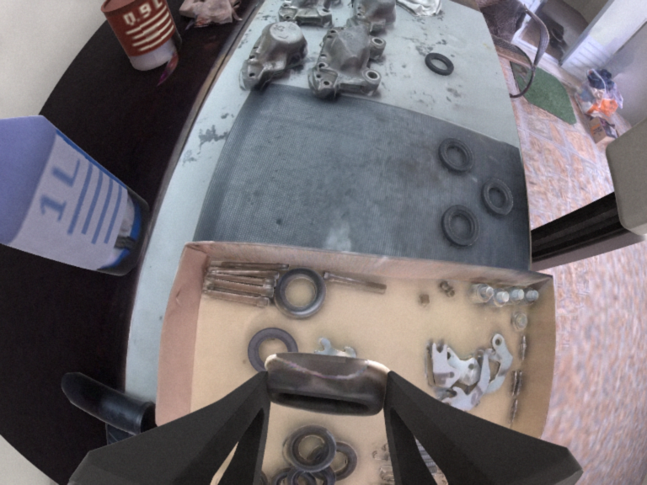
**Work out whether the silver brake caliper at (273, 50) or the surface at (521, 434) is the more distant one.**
silver brake caliper at (273, 50)

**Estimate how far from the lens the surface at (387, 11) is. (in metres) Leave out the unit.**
0.321

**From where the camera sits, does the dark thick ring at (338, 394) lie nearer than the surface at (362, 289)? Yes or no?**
Yes.

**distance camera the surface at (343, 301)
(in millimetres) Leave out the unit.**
256

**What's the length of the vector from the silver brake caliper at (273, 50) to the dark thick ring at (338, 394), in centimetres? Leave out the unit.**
34.4

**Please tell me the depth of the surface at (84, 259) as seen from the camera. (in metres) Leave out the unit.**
0.178

